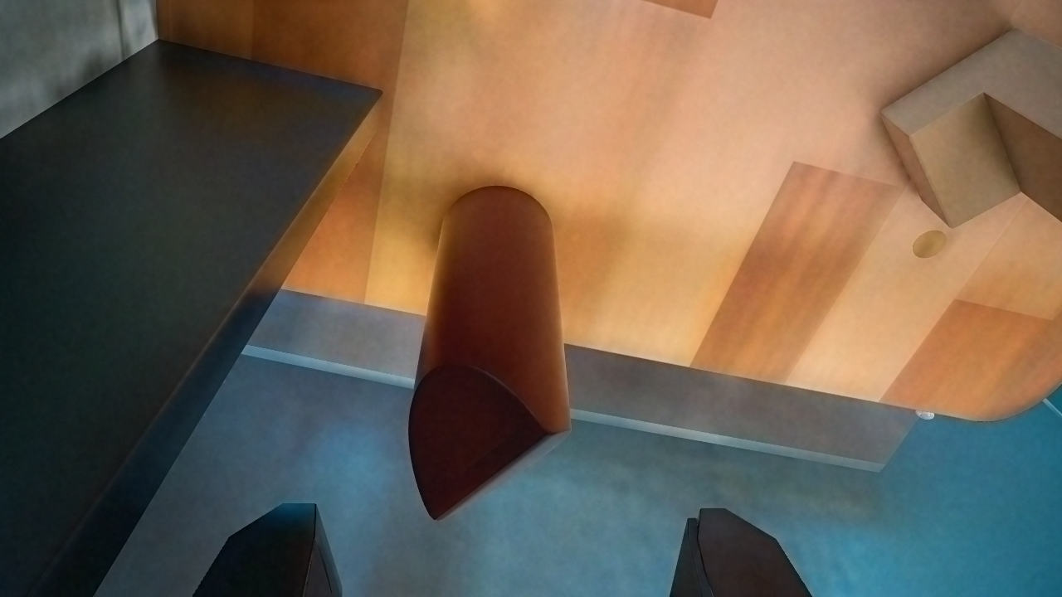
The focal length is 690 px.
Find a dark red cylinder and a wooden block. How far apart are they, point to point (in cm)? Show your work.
Dark red cylinder: pixel (506, 321), depth ≈ 11.8 cm
Wooden block: pixel (973, 166), depth ≈ 14.4 cm
Gap across the image ≈ 10.1 cm
Depth gap = 14.4 - 11.8 = 2.6 cm
Distance = √(gap across the image² + depth gap²) = √(10.1² + 2.6²) = 10.4 cm
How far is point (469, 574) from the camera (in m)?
0.20
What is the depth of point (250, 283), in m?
0.09
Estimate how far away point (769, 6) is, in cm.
14.0
